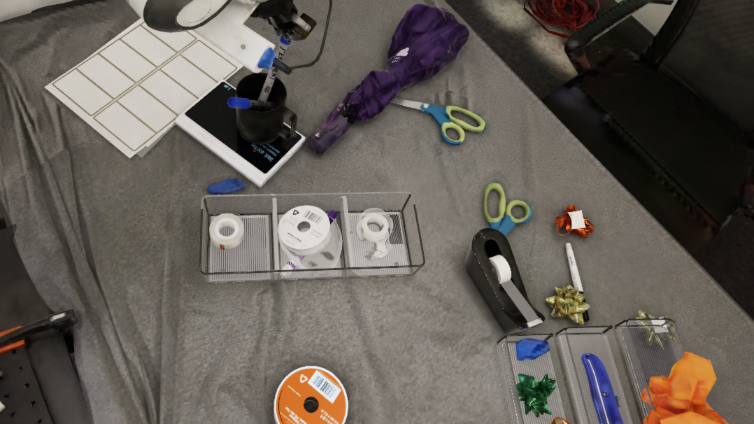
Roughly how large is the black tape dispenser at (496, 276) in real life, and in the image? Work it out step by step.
Physical size ≈ 15.5 cm
Edges: (476, 233), (522, 330)
Size in the image = √((522 - 476)² + (330 - 233)²) = 107 px
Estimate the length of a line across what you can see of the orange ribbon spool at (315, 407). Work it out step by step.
Physical size ≈ 10.0 cm
Edges: (273, 407), (348, 407)
Size in the image = 348 - 273 = 75 px
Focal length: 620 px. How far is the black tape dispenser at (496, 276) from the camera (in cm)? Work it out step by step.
Depth = focal length × physical size / size in the image = 620 × 15.5 / 107 = 89.8 cm
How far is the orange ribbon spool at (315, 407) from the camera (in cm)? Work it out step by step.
Depth = focal length × physical size / size in the image = 620 × 10.0 / 75 = 82.7 cm
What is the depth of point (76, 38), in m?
1.171
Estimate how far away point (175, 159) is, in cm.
104.6
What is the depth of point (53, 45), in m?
1.155
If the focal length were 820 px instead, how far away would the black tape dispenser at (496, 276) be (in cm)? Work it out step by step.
Depth = focal length × physical size / size in the image = 820 × 15.5 / 107 = 118.8 cm
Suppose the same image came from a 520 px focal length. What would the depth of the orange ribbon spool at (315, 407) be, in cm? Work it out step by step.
Depth = focal length × physical size / size in the image = 520 × 10.0 / 75 = 69.3 cm
